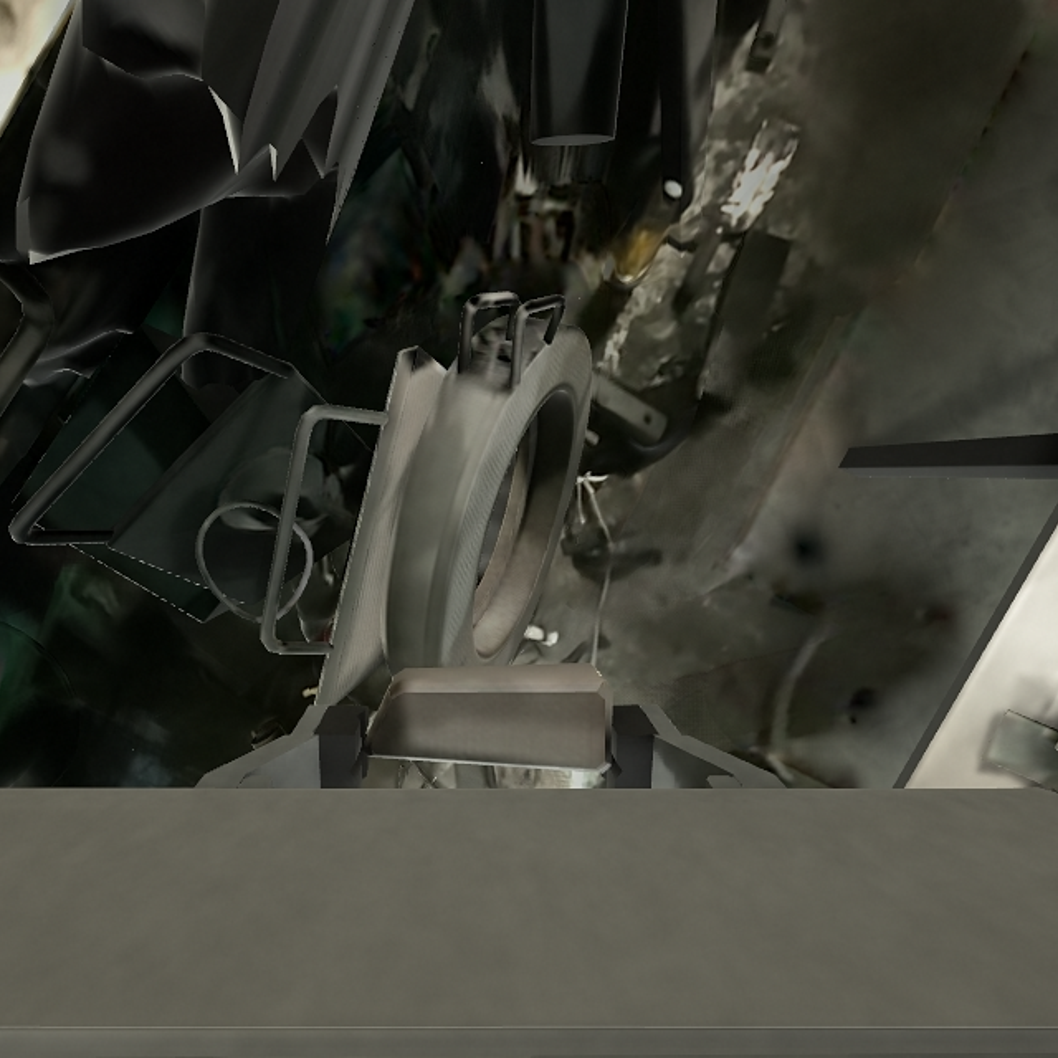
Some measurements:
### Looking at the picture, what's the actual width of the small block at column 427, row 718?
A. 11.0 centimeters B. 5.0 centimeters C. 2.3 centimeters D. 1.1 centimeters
C.

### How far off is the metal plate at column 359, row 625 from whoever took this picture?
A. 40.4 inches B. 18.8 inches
B.

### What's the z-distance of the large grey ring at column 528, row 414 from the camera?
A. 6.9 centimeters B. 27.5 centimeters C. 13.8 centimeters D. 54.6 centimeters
D.

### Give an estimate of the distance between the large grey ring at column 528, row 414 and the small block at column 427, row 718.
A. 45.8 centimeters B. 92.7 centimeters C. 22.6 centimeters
A.

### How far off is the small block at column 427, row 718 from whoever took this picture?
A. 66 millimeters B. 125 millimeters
B.

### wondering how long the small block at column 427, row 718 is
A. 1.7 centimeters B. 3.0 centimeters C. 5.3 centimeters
C.

